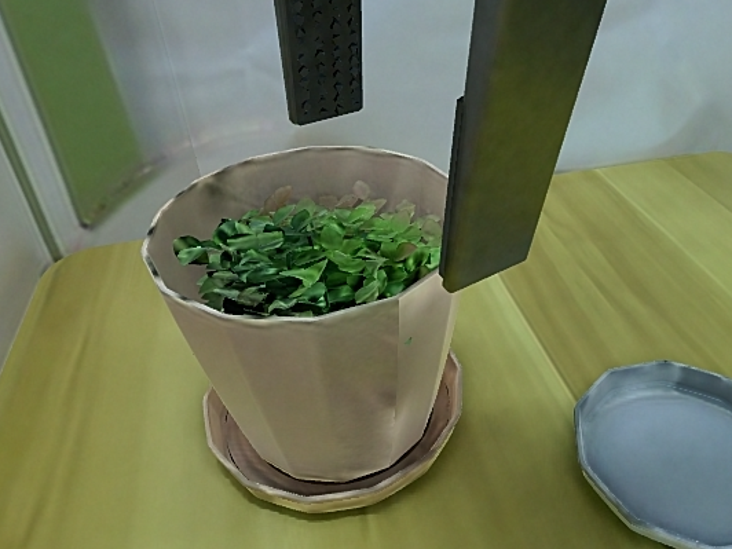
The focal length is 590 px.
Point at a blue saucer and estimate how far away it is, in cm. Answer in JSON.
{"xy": [727, 489], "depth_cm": 28.5}
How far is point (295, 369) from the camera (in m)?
0.219
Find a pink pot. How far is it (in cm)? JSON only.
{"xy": [284, 306], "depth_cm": 21.0}
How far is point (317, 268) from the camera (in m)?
0.224
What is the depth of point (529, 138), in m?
0.122
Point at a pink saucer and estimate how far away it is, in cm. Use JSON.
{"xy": [264, 475], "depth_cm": 29.8}
